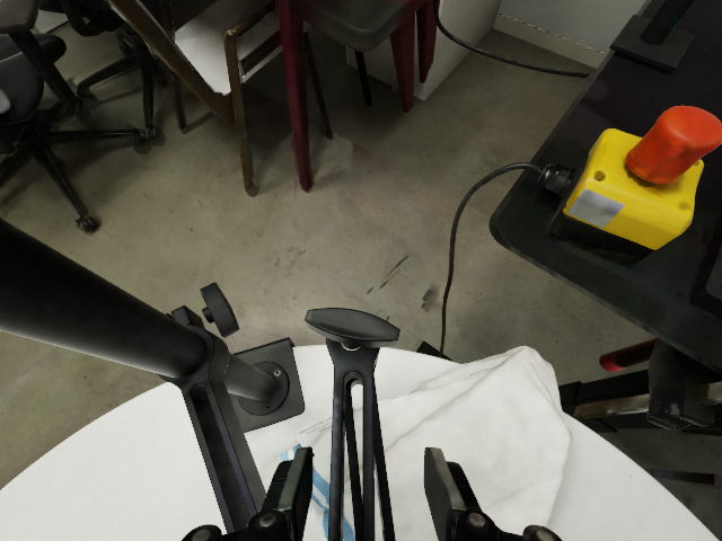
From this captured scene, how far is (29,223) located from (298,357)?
1521 mm

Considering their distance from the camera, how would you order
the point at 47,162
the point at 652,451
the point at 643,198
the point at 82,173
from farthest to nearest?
1. the point at 82,173
2. the point at 47,162
3. the point at 652,451
4. the point at 643,198

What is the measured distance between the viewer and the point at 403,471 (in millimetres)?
286

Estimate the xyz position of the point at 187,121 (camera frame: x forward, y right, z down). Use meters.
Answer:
(1.510, -0.779, -0.672)

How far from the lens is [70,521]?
1.050 ft

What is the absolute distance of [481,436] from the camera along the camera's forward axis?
1.012 ft

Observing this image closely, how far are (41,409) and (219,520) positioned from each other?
1092 millimetres

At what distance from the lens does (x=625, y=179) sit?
24.8cm

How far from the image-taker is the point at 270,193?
4.410 feet

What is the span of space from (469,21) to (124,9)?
135.8cm

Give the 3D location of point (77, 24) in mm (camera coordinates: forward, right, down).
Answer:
(1122, -949, -824)

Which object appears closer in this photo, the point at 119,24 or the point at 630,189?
the point at 630,189

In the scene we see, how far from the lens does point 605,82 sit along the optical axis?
1.282ft

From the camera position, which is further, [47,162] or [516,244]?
[47,162]

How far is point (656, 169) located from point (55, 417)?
1446 mm

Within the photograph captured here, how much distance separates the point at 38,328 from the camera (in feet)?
0.337

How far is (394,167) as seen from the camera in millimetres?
1399

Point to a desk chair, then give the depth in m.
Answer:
[18,74], 1.021 m

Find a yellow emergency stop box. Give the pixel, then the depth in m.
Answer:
[593, 213], 0.261 m
